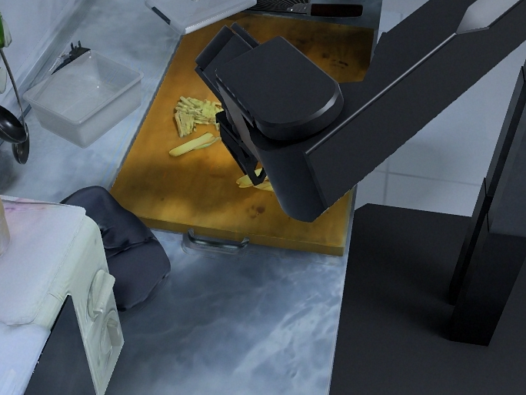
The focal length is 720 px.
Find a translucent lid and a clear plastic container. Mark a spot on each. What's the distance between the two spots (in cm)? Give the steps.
Translucent lid: pixel (208, 3), depth ≈ 131.2 cm
Clear plastic container: pixel (75, 97), depth ≈ 124.1 cm
Offset in the image plane ≈ 28.5 cm
Depth offset = 131.2 - 124.1 = 7.1 cm
Straight-line distance = sqrt(offset in the image plane^2 + depth offset^2) = sqrt(28.5^2 + 7.1^2) = 29.4 cm
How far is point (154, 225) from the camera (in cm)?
104.4
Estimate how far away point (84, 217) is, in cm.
71.7
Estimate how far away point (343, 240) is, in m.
1.014
